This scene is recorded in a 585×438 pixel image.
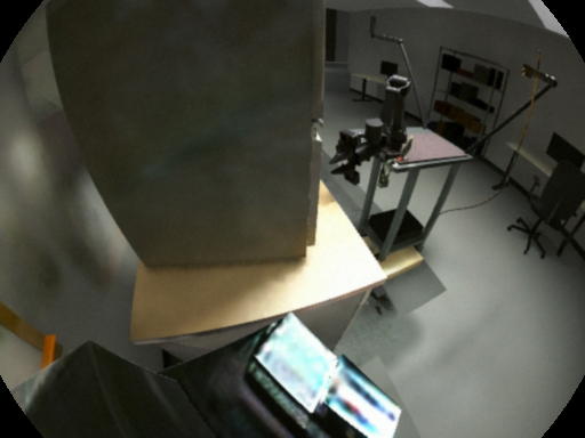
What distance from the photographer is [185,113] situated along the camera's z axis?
0.301 m

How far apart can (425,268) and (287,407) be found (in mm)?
1766

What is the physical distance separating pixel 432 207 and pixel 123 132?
2527mm

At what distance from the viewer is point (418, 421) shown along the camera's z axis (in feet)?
2.510

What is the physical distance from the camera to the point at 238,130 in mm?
335

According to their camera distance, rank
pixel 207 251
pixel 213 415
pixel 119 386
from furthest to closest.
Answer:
pixel 207 251, pixel 213 415, pixel 119 386

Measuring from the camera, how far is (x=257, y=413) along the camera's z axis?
142 mm

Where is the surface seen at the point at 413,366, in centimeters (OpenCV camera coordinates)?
(71.6, 87.9, 102.6)

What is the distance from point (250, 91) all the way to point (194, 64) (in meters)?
0.095

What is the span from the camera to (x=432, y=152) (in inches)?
39.05

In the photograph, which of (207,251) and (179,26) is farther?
(207,251)

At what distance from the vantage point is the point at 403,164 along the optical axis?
2.944 ft

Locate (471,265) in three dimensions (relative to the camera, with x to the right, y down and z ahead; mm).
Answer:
(1552, 402, 1531)

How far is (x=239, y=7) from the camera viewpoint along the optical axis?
0.206m

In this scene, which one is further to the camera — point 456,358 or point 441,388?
point 456,358

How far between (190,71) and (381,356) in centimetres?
148.5

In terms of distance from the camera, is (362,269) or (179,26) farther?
(362,269)

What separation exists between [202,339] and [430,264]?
171.7 centimetres

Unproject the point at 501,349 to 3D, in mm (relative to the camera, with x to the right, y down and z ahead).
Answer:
(1497, 939, 951)

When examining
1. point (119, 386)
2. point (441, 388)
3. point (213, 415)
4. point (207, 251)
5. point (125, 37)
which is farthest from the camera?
point (441, 388)

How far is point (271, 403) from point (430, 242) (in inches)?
79.29

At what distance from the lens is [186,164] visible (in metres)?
0.361

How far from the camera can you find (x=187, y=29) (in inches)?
8.40
